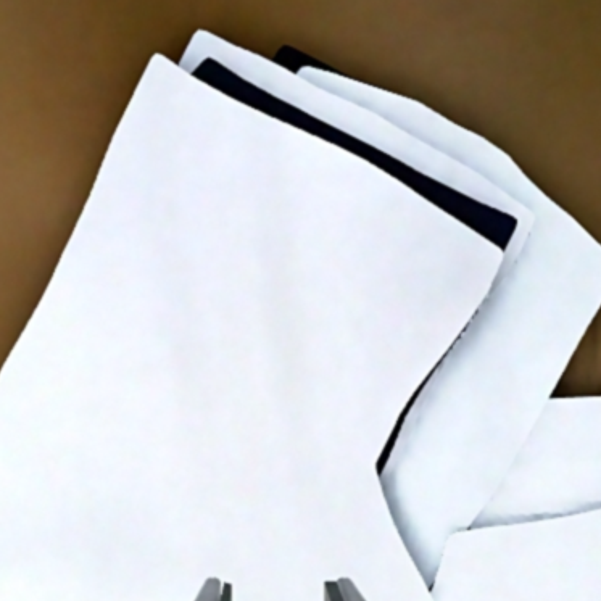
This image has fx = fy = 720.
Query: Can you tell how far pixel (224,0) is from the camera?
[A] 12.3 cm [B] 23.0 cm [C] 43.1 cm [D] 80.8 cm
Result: [B]
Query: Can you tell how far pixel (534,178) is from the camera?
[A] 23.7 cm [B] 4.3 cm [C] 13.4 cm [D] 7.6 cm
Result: [A]
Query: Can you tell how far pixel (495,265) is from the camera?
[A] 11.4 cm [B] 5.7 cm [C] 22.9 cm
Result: [C]
